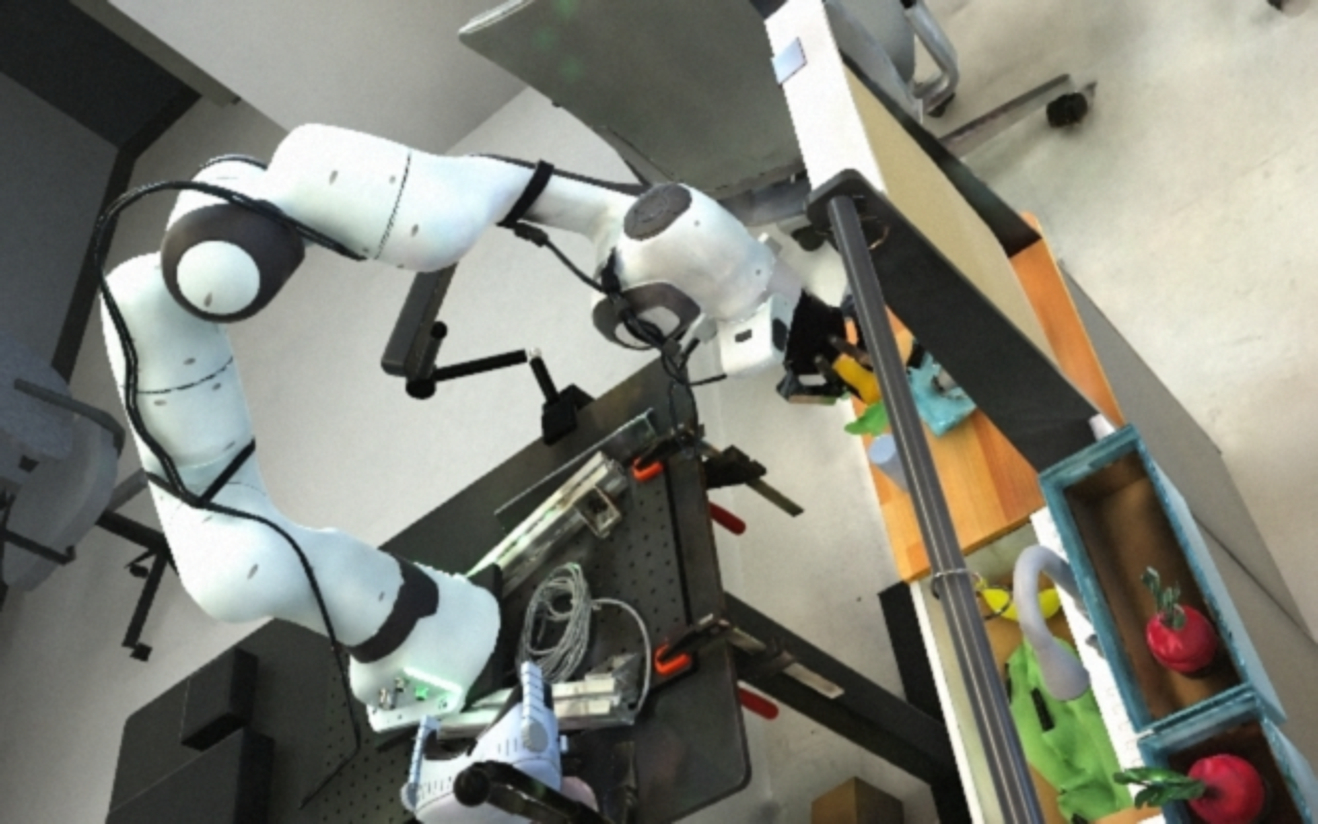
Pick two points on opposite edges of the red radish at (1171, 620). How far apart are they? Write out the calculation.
Real size ≈ 4.1 cm
Edge pixels: (1147, 640), (1188, 607)
Size in the image = √((1188 - 1147)² + (640 - 607)²) = 53 px
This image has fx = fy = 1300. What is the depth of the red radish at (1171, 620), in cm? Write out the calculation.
Depth = focal length · real size / size in the image = 1300 · 4.1 / 53 = 100.6 cm
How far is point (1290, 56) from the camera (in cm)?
214.9
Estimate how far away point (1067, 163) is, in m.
2.36
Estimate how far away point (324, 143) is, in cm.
115.5
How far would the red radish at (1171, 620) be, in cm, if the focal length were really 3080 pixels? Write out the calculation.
Depth = focal length · real size / size in the image = 3080 · 4.1 / 53 = 238.3 cm
